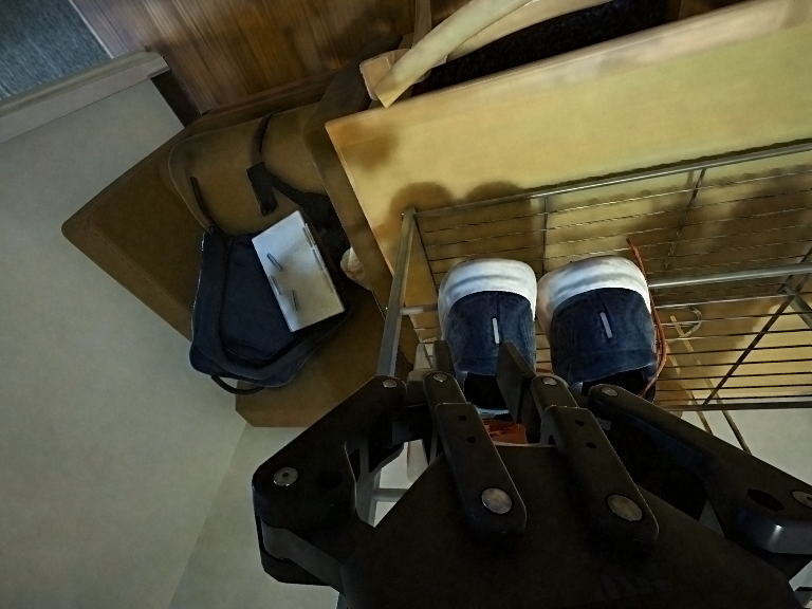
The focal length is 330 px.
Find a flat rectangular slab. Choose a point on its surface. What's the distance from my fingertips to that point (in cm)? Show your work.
Where the fingertips would meet: at (472, 358), depth ≈ 16.9 cm
Flat rectangular slab: at (301, 257), depth ≈ 92.8 cm
Forward = object depth - fingertip depth = 92.8 - 16.9 = 75.9 cm
Right of the fingertips ≈ -32.2 cm
Down from the fingertips ≈ -15.8 cm
Total distance = √(forward² + right² + down²) = √(75.9² + (-32.2)² + (-15.8)²) = 83.9 cm
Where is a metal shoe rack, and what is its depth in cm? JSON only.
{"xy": [393, 331], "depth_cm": 37.0}
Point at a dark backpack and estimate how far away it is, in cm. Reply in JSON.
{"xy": [238, 300], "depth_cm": 92.1}
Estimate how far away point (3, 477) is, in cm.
64.8
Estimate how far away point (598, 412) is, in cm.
11.4
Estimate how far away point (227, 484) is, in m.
1.11
